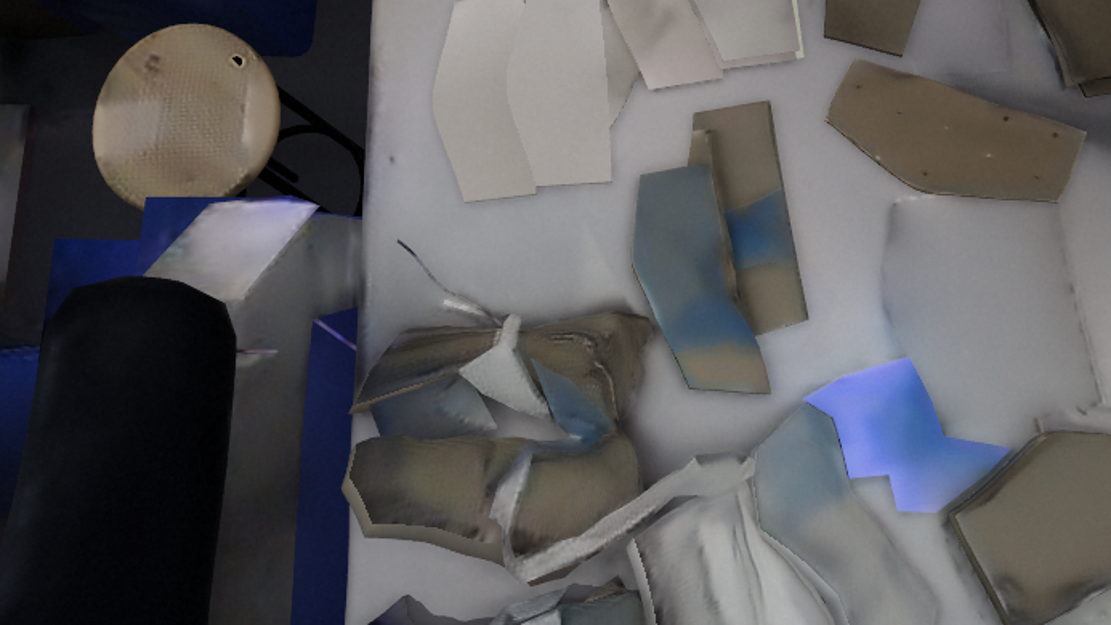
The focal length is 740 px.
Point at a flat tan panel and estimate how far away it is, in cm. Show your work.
Position in the image: (1028, 159)
Edge pixels: (933, 193), (966, 93)
Apparent size = sqrt((966 - 933)^2 + (193 - 93)^2) = 105 px
True size: about 9.1 cm
Depth = focal length * true size / apparent size = 740 * 9.1 / 105 = 64.1 cm
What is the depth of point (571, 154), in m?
0.662
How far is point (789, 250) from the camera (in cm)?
61.8
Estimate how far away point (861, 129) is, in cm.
62.6
